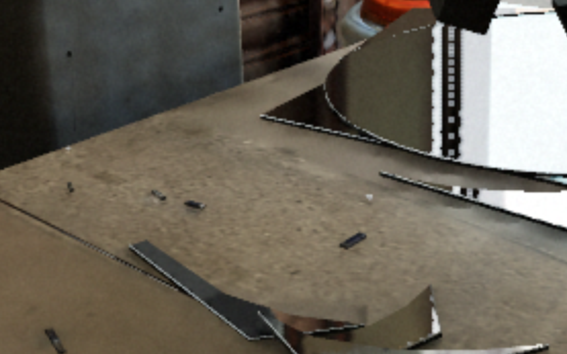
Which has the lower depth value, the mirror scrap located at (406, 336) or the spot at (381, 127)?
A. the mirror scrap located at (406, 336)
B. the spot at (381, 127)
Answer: A
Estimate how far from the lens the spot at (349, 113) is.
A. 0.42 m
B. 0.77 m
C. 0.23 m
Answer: B
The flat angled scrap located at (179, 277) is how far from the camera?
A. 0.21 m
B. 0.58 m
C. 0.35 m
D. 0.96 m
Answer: B
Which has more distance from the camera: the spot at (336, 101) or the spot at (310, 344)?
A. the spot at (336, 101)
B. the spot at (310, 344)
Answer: A
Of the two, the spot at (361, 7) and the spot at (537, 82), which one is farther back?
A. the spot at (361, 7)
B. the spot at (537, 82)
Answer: A
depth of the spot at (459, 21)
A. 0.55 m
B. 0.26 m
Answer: A
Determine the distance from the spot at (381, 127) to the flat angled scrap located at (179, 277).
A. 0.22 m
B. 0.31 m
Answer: A
